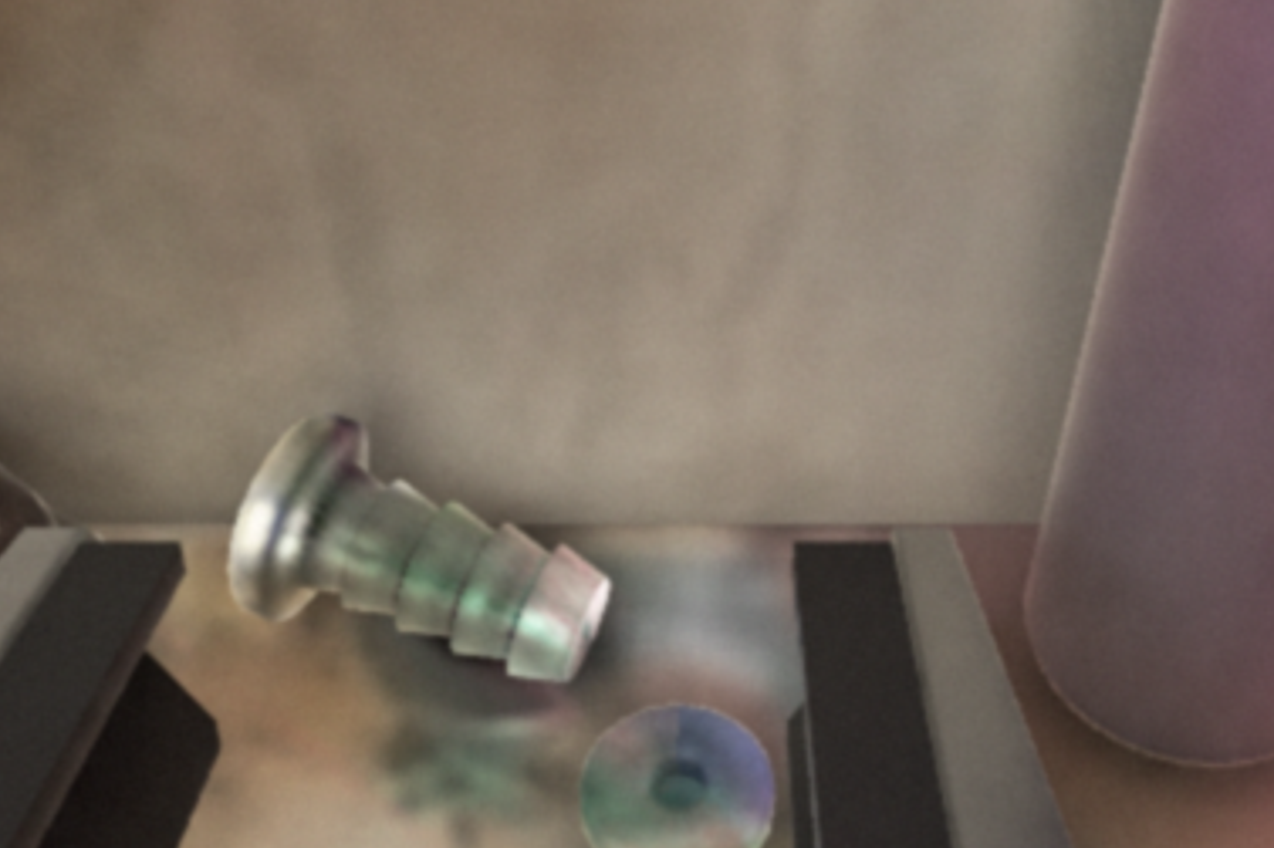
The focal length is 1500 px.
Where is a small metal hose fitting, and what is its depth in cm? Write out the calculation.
Position in the image: (309, 491)
Edge pixels: (246, 495), (594, 634)
Apparent size = √((594 − 246)² + (634 − 495)²) = 375 px
Actual size ≈ 3.6 cm
Depth = focal length × actual size ÷ apparent size = 1500 × 3.6 ÷ 375 = 14.4 cm
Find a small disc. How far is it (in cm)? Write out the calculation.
Position in the image: (664, 771)
Edge pixels: (581, 797), (773, 797)
Apparent size = 773 − 581 = 192 px
Actual size ≈ 1.7 cm
Depth = focal length × actual size ÷ apparent size = 1500 × 1.7 ÷ 192 = 13.3 cm
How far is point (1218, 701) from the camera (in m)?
0.135
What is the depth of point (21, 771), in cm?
9.1
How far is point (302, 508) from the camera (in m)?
0.146
